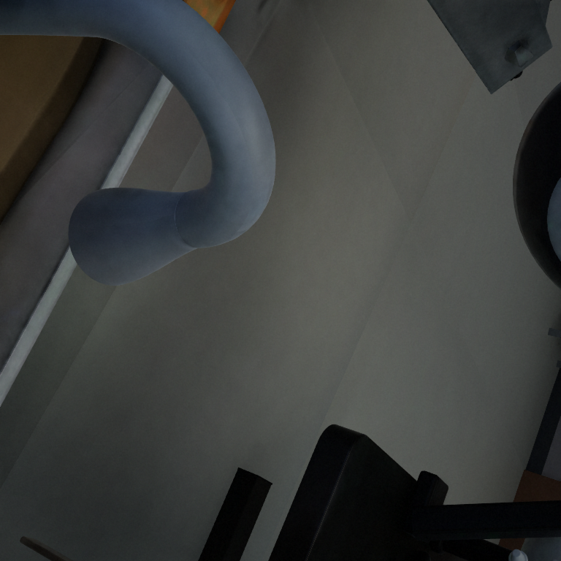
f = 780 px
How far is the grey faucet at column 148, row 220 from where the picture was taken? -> Measured from the camera, the grey faucet at column 148, row 220 is 0.27 m away.
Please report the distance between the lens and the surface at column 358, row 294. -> Seen from the camera, the surface at column 358, row 294 lies at a depth of 2.06 m.
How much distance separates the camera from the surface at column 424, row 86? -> Along the camera's viewing axis, the surface at column 424, row 86 is 2.14 m out.
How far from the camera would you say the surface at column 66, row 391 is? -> The range from the camera to the surface at column 66, row 391 is 1.26 m.
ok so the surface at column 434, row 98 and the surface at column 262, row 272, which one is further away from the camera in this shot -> In terms of distance to the camera, between the surface at column 434, row 98 and the surface at column 262, row 272 the larger belongs to the surface at column 434, row 98.
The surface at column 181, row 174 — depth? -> The camera depth at the surface at column 181, row 174 is 1.39 m.
